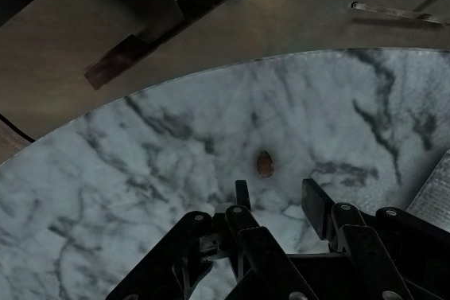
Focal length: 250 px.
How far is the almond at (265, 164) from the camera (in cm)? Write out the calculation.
Actual size ≈ 2.1 cm
Edge pixels: (265, 150), (265, 178)
Size in pixels = 178 - 150 = 28 px
Distance from the camera = focal length × actual size / size in pixels = 250 × 2.1 / 28 = 18.8 cm
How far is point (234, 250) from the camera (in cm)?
12.1
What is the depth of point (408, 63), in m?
0.18
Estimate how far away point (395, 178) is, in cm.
19.9
